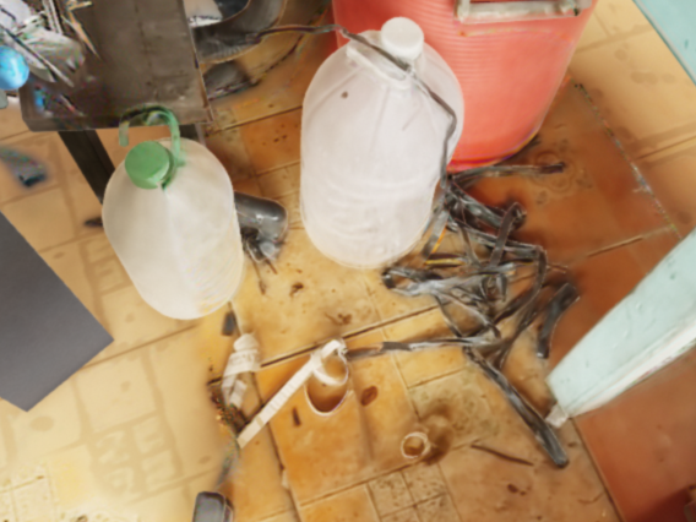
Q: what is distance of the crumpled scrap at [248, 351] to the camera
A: 95.4 cm
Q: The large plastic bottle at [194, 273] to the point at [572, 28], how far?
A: 52.6 cm
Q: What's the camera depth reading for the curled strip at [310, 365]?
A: 94.5 cm
